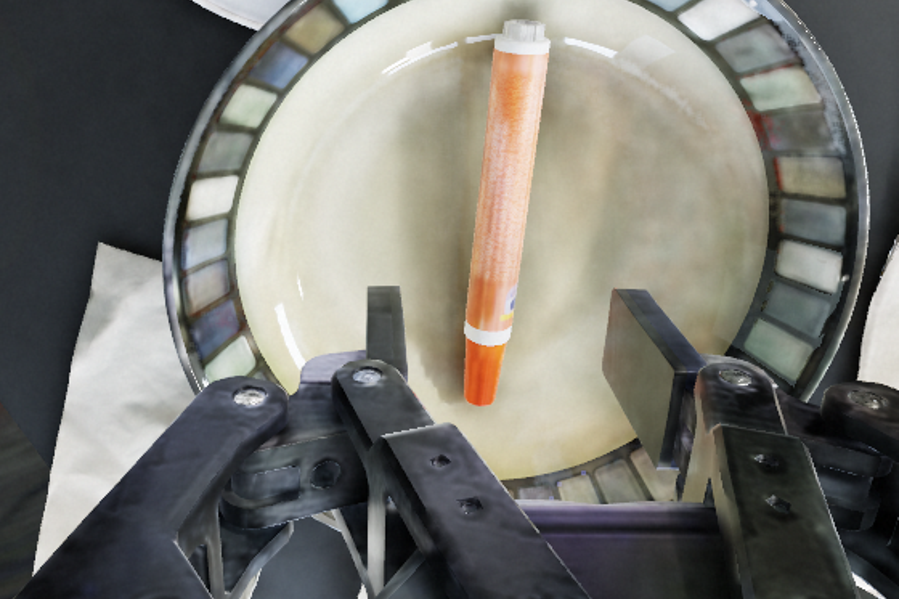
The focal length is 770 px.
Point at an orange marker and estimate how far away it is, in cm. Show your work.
Location: (503, 251)
Endpoints: (484, 345), (525, 19)
Span in the image = √((525 - 484)² + (345 - 19)²) = 329 px
True span ≈ 10.5 cm
Distance = focal length × true span / span in the image = 770 × 10.5 / 329 = 24.6 cm
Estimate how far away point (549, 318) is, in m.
0.283
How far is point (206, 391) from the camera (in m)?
0.120
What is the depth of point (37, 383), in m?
0.301
